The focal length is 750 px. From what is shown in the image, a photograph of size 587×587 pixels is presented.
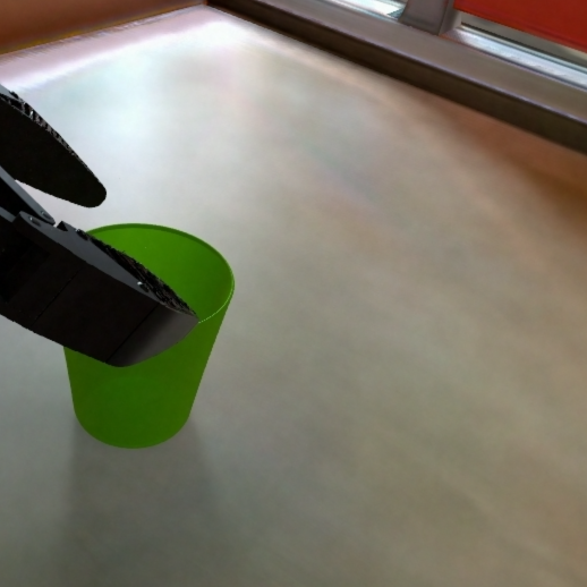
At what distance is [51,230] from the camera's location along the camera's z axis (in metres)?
0.209

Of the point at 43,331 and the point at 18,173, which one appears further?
the point at 18,173

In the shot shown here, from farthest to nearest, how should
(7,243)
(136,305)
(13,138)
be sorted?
(13,138)
(136,305)
(7,243)

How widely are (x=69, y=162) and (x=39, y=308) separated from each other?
13.3cm

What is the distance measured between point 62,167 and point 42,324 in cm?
13.2

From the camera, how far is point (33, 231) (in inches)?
7.90

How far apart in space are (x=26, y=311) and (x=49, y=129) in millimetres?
137

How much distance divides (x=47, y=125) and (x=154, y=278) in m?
0.119

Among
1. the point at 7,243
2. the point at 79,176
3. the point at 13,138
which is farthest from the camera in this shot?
the point at 79,176

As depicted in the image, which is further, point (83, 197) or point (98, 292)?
point (83, 197)

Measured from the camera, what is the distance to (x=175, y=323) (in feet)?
0.822

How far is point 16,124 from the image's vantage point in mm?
305

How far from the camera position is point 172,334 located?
0.262 metres

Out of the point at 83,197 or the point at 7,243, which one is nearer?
the point at 7,243

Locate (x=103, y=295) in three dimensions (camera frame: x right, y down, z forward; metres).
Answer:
(-0.056, 0.000, 0.219)

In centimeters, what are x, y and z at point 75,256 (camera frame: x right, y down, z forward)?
(-6.1, -1.0, 20.8)

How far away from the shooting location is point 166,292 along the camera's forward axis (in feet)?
0.831

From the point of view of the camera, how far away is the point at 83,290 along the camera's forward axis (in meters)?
0.215

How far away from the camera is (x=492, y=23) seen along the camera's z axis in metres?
1.016

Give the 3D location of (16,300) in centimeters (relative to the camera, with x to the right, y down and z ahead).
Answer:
(-7.8, 0.2, 20.8)

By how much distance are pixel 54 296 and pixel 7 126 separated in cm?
12.5

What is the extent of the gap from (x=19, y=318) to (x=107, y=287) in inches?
1.01

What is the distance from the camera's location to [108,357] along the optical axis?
0.235 meters
